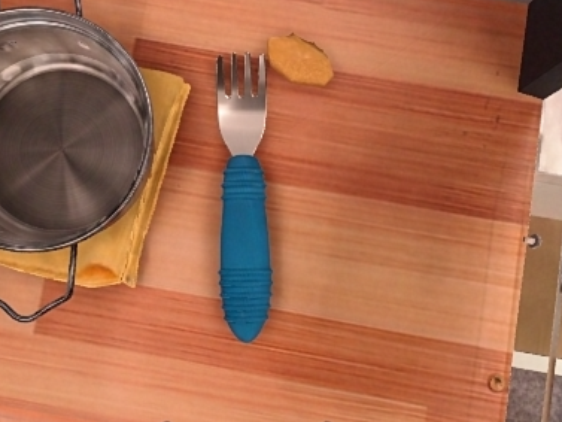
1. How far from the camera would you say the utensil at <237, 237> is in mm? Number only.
183
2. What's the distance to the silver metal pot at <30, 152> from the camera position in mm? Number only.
190
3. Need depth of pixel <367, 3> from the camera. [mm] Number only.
226
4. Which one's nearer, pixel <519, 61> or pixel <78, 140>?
pixel <78, 140>
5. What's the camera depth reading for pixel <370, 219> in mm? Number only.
208
